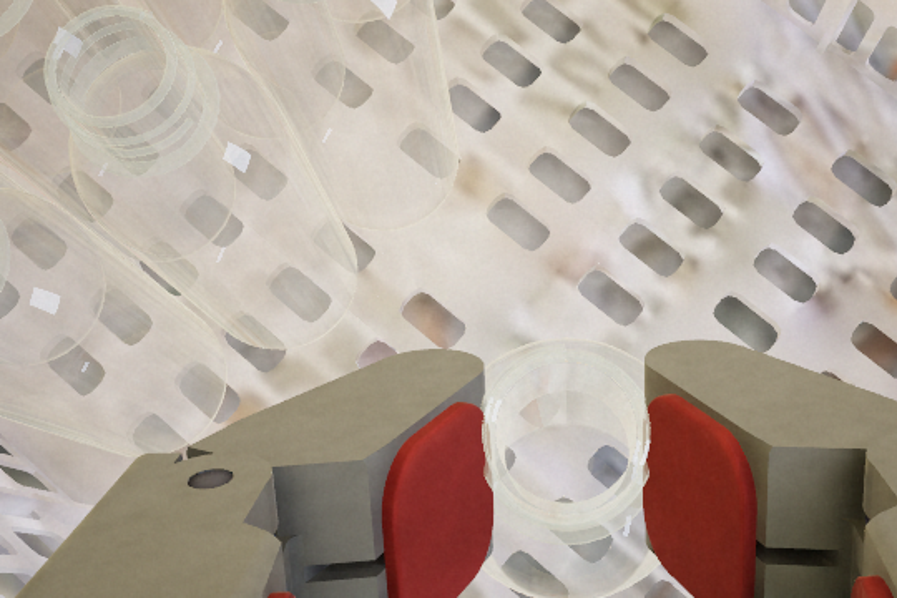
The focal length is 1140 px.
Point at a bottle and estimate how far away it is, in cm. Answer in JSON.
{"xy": [176, 137], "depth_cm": 24.4}
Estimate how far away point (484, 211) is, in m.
0.404
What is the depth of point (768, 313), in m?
0.394
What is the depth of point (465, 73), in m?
0.417
